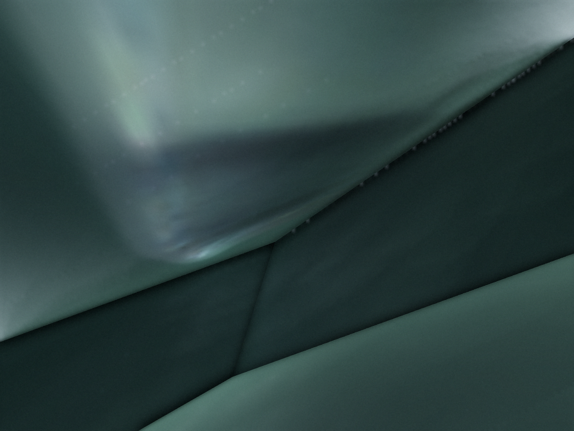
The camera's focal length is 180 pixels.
Give the 3D distance separating the surface at column 452, row 47 and the surface at column 208, row 183. Round it.

7 centimeters

What's the distance between the surface at column 363, row 223 and the surface at column 337, row 308? Round it.

3 centimeters

Along the viewing direction, how far away is the surface at column 363, row 223? Round it.

7 centimeters

So how far is the surface at column 304, row 242 from the surface at column 372, row 90? Round it.

6 centimeters

Distance of the surface at column 452, row 47 from the lens? Round it.

4 centimeters

